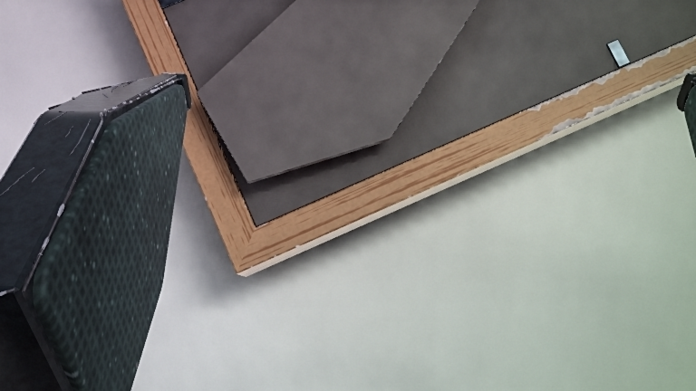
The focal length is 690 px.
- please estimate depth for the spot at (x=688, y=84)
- roughly 4 inches
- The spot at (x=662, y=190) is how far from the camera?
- roughly 8 inches
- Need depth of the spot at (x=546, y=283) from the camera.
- roughly 8 inches
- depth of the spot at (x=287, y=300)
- roughly 8 inches
